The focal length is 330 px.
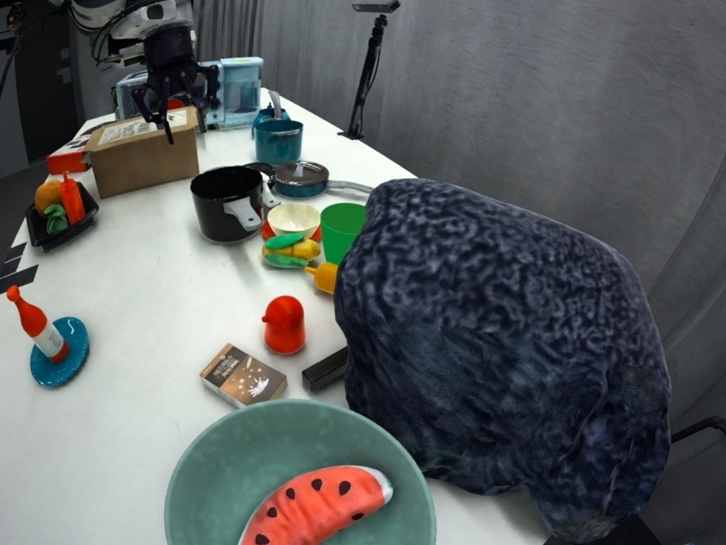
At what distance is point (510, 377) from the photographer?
215mm

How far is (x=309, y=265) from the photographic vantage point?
1.510 feet

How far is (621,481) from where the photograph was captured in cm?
19.3

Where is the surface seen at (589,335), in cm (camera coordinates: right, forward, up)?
(18.8, 22.8, -5.2)

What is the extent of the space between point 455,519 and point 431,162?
3.207ft

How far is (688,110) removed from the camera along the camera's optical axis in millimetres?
353

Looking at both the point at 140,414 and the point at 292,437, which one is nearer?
the point at 292,437

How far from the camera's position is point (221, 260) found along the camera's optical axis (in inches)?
17.58

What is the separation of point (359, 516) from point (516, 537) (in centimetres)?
15.8

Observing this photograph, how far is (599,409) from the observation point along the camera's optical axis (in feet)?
0.687

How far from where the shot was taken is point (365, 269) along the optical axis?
0.224 metres

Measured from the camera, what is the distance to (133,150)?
0.525 metres

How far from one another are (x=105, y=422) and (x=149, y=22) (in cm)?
46.7

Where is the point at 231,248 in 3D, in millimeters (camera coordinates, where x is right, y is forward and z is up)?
(-197, 470, 36)

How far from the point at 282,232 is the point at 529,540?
47.1 cm

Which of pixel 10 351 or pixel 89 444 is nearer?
pixel 89 444

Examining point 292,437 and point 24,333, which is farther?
point 24,333
